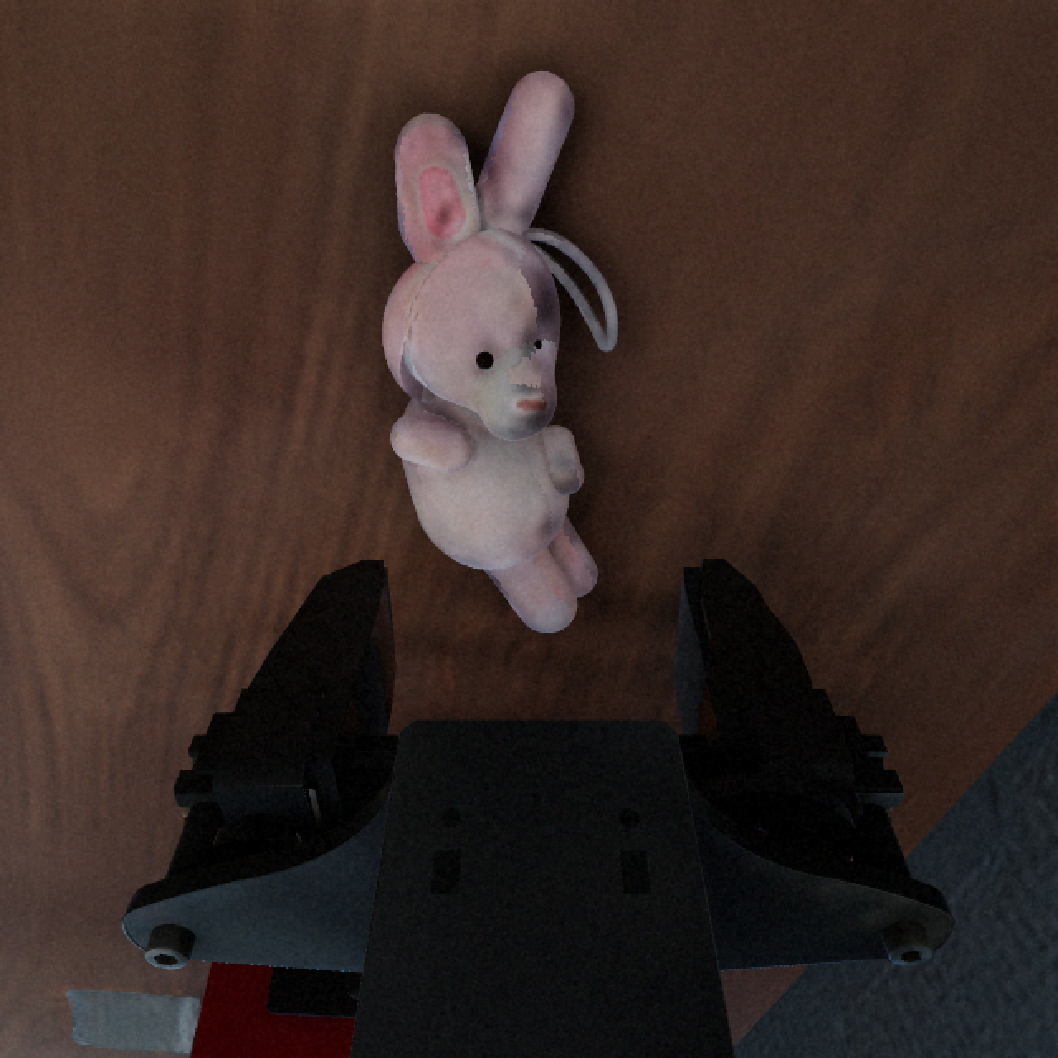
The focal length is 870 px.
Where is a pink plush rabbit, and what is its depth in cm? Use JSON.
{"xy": [493, 491], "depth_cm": 17.6}
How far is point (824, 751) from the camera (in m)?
0.116
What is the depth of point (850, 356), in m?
0.194
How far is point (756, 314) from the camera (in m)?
0.187
